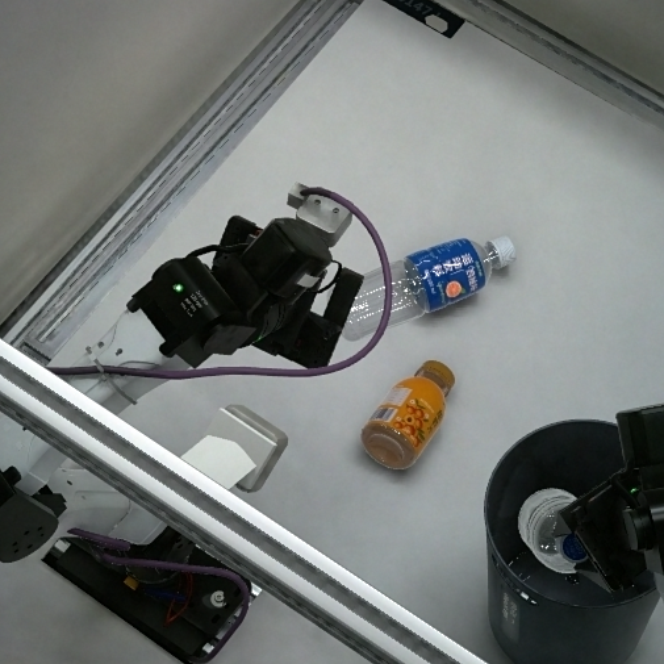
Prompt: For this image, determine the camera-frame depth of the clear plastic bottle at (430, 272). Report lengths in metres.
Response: 2.53 meters from the camera.

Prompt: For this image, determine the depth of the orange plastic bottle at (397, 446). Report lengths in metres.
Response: 2.45 meters from the camera.

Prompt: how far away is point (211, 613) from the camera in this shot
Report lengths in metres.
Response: 2.39 meters from the camera.

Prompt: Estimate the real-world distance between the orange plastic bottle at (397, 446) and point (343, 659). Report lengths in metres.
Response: Just about 0.23 meters.

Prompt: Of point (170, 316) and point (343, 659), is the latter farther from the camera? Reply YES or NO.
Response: YES

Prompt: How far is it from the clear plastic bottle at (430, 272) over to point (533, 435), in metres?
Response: roughly 0.34 meters

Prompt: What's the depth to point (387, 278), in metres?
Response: Point (387, 278) sits about 2.10 meters away.

